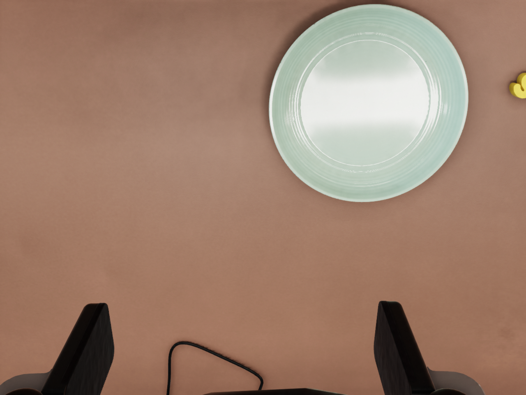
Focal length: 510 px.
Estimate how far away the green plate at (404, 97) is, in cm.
50.2
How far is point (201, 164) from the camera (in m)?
0.571
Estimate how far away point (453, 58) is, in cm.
49.7
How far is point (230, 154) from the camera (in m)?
0.565
